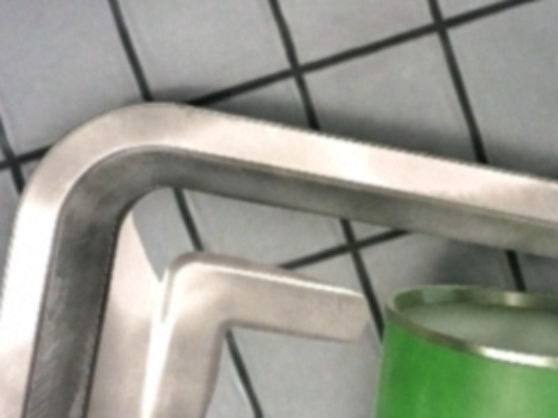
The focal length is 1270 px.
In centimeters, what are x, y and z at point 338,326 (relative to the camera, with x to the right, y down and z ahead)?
(1.5, 3.0, 32.7)

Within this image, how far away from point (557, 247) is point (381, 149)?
52mm

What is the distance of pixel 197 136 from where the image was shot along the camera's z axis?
0.307 m

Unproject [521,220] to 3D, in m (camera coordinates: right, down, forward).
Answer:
(0.058, 0.003, 0.304)

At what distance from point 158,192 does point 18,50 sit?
0.049 metres

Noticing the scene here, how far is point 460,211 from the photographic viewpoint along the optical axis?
1.004 feet

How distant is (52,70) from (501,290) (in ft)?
0.413

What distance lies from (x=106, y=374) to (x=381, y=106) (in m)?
0.099

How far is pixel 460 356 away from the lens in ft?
0.861

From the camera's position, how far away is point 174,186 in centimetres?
32.5

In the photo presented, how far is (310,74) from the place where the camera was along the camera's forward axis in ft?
1.045

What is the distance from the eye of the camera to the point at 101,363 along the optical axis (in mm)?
333

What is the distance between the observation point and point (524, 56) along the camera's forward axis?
31.3 cm

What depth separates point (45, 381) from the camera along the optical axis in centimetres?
32.2
